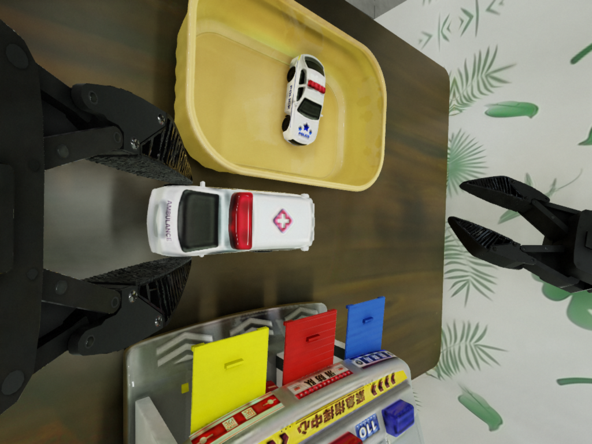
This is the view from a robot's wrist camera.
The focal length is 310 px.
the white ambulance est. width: 0.04 meters
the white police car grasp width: 0.04 meters
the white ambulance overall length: 0.11 meters
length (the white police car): 0.10 meters
